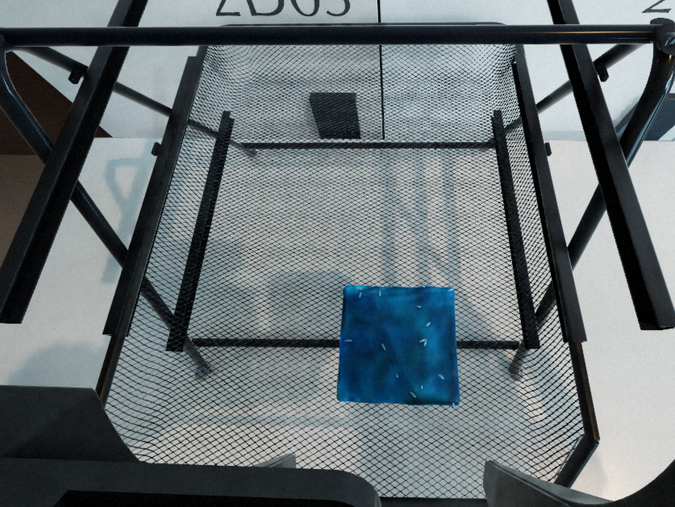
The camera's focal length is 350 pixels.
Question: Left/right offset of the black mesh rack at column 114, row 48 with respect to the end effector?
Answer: 168 mm to the left

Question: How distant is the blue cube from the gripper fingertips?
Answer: 55 mm

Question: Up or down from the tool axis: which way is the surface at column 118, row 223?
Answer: up

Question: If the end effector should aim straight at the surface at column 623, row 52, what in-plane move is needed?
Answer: 111 mm to the right and 165 mm up

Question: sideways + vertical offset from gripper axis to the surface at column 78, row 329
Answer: 311 mm to the left and 62 mm down

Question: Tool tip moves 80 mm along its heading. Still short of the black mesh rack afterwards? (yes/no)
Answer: yes

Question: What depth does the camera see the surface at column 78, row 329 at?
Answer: 344 mm

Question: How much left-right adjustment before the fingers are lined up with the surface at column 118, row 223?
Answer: 309 mm to the left

